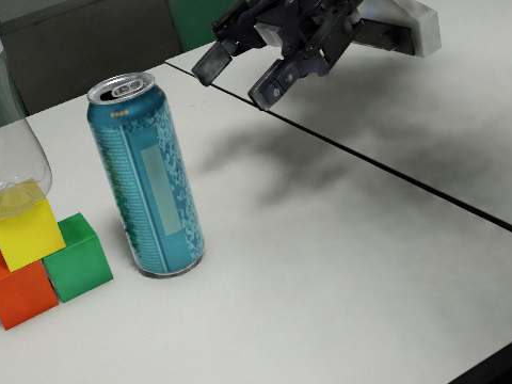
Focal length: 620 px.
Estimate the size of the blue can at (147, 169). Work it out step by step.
Real size ≈ 17.0 cm
Edges: (116, 76), (181, 271)
Size in pixels = sqrt((181 - 116)^2 + (271 - 76)^2) = 206 px
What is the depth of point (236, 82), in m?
0.889
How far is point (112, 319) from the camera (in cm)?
50.9
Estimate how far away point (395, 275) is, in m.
0.475
